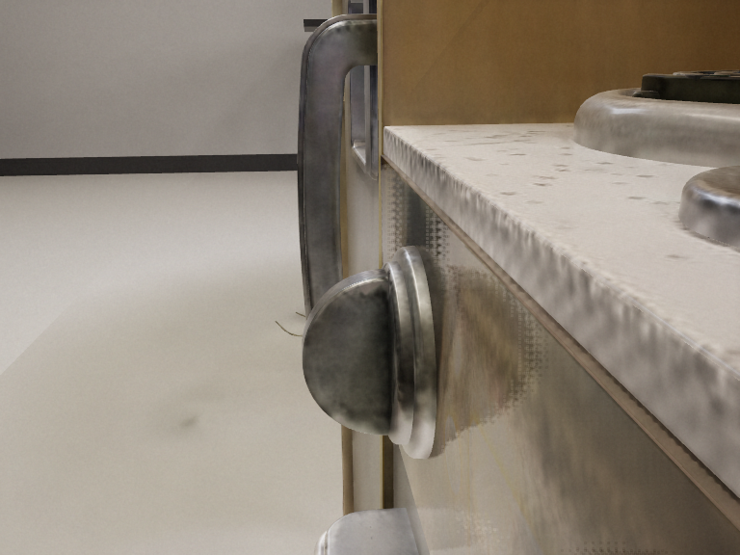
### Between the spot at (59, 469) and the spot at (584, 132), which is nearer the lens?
spot at (584, 132)

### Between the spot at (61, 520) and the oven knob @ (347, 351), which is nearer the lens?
oven knob @ (347, 351)

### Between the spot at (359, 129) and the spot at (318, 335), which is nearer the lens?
spot at (318, 335)

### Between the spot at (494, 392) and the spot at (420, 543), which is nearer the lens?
spot at (494, 392)

